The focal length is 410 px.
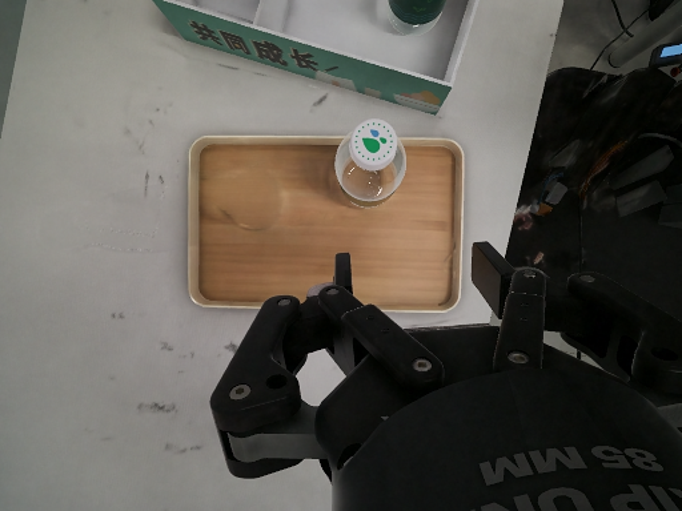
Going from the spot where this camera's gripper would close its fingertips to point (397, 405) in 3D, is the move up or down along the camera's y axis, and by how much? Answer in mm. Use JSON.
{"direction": "down", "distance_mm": 36}

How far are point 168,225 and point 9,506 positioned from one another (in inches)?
15.17

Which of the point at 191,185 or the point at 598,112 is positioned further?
the point at 598,112

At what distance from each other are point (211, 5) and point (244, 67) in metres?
0.072

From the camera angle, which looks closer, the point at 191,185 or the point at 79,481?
the point at 191,185

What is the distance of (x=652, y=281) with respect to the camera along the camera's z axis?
2.734ft

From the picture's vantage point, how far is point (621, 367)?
13.4 centimetres

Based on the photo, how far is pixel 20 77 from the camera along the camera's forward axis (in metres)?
0.470

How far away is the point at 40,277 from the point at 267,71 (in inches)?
13.99

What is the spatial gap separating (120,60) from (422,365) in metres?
0.516

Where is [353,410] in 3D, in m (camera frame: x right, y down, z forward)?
(0.003, 0.040, 0.105)

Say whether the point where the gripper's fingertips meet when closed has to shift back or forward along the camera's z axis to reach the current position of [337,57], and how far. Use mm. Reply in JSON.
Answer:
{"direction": "forward", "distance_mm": 182}

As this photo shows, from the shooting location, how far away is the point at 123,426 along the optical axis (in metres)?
0.478

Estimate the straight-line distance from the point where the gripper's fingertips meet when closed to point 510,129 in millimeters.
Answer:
327

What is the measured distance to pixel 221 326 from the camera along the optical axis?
1.547ft

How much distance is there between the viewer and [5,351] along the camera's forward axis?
48.0cm

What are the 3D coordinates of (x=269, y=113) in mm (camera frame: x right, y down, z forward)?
(-81, -161, 464)

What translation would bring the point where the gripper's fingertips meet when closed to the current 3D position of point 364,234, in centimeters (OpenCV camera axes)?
(-0.9, -2.6, 25.1)

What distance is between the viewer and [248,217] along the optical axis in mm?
462

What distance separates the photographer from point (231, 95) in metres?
0.464

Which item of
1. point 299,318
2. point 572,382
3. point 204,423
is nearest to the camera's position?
point 572,382

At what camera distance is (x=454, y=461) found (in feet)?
0.205

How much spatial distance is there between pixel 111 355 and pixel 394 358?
469 mm

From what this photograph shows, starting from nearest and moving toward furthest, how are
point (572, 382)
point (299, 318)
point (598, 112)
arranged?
point (572, 382), point (299, 318), point (598, 112)

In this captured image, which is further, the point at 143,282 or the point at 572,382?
the point at 143,282

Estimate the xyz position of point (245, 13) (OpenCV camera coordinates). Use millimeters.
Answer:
(-104, -264, 446)

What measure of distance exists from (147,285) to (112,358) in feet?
0.313
